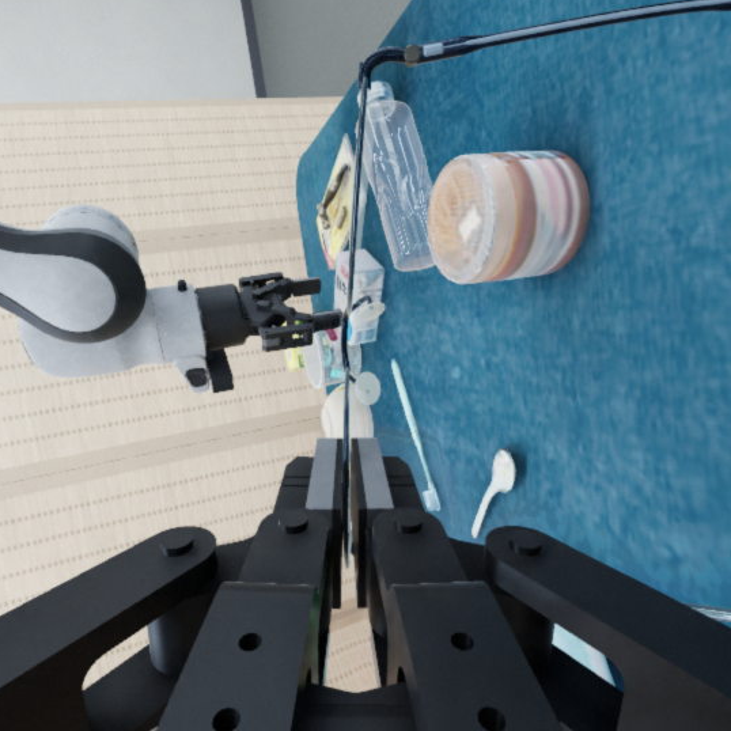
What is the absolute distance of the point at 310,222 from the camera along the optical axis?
83.5 cm

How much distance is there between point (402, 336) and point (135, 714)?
1.723 feet

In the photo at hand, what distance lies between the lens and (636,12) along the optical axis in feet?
0.367

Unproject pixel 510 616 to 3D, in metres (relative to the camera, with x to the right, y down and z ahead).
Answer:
(0.022, 0.039, 0.076)

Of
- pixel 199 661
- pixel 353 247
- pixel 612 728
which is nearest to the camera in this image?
pixel 199 661

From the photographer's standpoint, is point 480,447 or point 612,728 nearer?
point 612,728

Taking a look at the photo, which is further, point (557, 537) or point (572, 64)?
point (557, 537)

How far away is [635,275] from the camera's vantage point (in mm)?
288

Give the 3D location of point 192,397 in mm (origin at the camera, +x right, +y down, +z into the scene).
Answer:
(-421, 78, 1161)

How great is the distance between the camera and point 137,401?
3.675 ft

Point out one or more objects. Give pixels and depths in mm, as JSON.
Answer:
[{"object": "white spoon", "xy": [506, 468], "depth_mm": 432}, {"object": "light toothbrush", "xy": [430, 502], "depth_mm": 561}, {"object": "striped jar", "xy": [540, 188], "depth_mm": 295}]

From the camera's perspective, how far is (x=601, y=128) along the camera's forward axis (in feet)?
0.957

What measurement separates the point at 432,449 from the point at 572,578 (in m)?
0.496

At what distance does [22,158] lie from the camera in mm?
1168

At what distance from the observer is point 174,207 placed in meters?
1.208

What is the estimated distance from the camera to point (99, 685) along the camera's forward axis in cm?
7.3

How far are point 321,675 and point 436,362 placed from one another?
45.1 cm

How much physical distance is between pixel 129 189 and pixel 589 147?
1.195 metres
